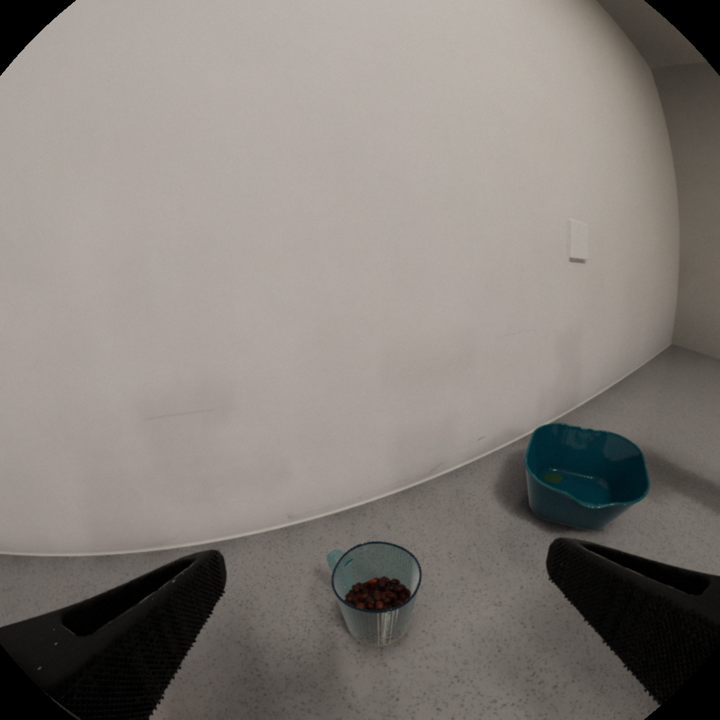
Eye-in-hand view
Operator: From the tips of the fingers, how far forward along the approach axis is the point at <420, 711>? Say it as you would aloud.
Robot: one hundred fourteen millimetres
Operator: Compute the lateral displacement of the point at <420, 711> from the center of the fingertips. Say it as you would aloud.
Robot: right forty-nine millimetres
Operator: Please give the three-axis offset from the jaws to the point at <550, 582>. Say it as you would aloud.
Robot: right two hundred thirty-nine millimetres; down two hundred eleven millimetres; forward two hundred thirty-four millimetres
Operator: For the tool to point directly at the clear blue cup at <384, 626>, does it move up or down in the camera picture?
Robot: down
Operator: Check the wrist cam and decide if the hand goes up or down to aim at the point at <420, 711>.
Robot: down
